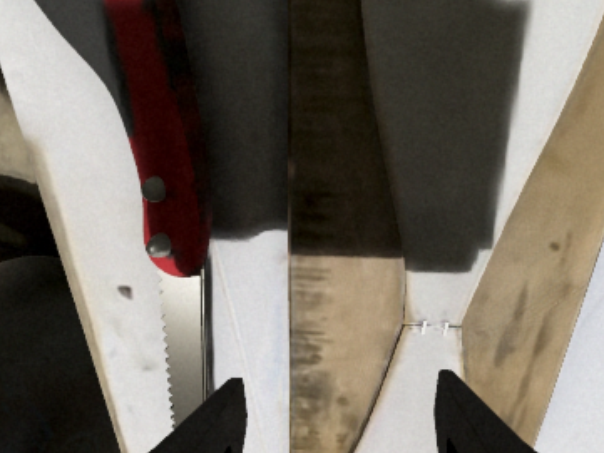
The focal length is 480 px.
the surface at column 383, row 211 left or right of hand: right
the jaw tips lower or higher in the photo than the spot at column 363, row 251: lower
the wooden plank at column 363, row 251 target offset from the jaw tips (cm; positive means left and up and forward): -0.6, 0.9, 5.5
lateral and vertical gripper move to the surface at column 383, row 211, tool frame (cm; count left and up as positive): -1.3, 2.3
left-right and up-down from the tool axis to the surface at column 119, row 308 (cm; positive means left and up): 8.7, -2.4
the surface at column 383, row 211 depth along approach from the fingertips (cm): 5.5
